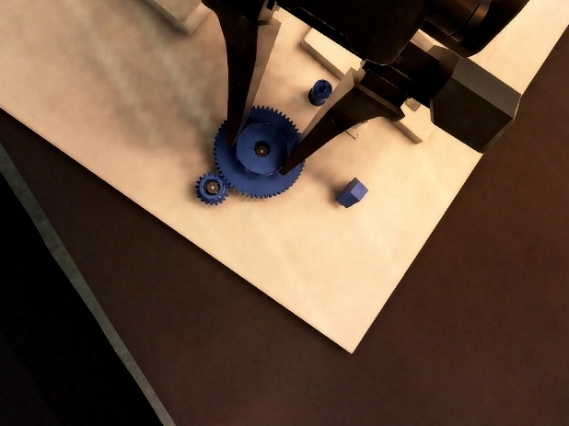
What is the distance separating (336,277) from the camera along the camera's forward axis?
0.734ft

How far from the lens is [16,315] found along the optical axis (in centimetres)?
70.8

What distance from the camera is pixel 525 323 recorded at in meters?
0.26

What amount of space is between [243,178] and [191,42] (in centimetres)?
10.2

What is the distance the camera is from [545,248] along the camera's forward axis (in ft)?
0.86

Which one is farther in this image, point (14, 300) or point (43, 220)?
point (43, 220)

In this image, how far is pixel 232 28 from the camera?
0.13 metres

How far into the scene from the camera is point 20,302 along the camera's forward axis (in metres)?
0.74

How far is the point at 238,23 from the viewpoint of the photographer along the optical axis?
0.418 ft

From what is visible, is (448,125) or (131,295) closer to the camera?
(448,125)

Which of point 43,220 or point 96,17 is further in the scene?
point 43,220

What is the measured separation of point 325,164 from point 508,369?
0.23 m

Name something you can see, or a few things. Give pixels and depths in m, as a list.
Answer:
- small blue block (347,200): 0.206 m
- small blue gear (223,188): 0.190 m

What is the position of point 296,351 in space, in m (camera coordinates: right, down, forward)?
(0.009, 0.103, 0.225)

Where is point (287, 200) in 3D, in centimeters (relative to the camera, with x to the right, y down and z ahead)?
(0.2, -0.9, 21.8)

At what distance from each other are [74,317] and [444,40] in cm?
110.3

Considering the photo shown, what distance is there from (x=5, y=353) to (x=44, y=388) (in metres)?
0.12

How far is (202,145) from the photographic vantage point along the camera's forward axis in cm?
20.7
